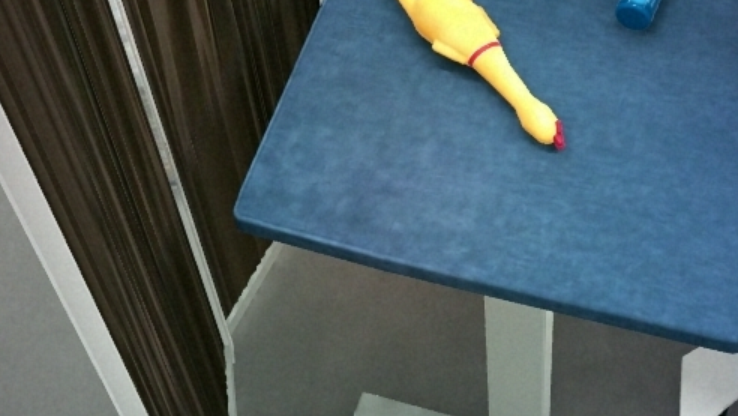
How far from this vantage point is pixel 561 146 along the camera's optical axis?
178.2 centimetres

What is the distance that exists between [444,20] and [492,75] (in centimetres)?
8.6

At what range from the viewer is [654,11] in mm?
1865

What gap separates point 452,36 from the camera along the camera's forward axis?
1.837 metres

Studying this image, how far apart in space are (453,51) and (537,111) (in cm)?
13.0

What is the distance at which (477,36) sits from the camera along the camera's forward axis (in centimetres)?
182.8

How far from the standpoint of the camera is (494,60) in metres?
1.822

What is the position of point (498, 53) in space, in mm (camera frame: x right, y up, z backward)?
(149, 178, -1827)

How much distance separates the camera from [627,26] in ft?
6.167

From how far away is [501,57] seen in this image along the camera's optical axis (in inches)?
71.89

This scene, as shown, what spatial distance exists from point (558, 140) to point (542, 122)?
0.090 ft

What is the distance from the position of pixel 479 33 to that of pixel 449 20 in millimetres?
38

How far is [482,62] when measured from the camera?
1.827m

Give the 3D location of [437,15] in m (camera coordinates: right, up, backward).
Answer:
(0.079, 0.223, -1.843)
